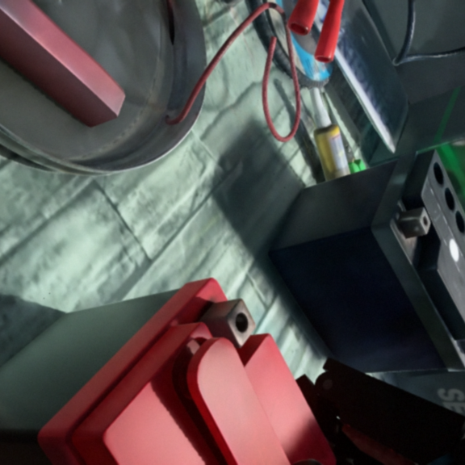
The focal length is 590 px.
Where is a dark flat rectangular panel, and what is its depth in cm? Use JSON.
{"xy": [375, 90], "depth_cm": 45.9}
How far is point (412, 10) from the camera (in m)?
0.342
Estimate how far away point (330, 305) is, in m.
0.353
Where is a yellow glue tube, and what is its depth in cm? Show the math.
Pixel: (328, 149)
Edge pixels: (313, 136), (338, 129)
Size in pixels = √((338 - 313)² + (136 - 129)²) = 26 px
True size ≈ 1.7 cm
Distance from the camera = focal length × true size / size in pixels = 590 × 1.7 / 26 = 38.6 cm
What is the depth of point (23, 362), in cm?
20.2
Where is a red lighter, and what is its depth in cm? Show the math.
Pixel: (58, 76)
Edge pixels: (17, 70), (55, 23)
Size in pixels = √((55 - 17)² + (70 - 23)²) = 60 px
True size ≈ 2.5 cm
Distance from the camera = focal length × true size / size in pixels = 590 × 2.5 / 60 = 24.6 cm
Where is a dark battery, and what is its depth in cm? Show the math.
Pixel: (417, 309)
Edge pixels: (340, 176), (428, 369)
Size in pixels = √((428 - 340)² + (369 - 176)²) = 212 px
True size ≈ 12.9 cm
Distance from the camera = focal length × true size / size in pixels = 590 × 12.9 / 212 = 35.9 cm
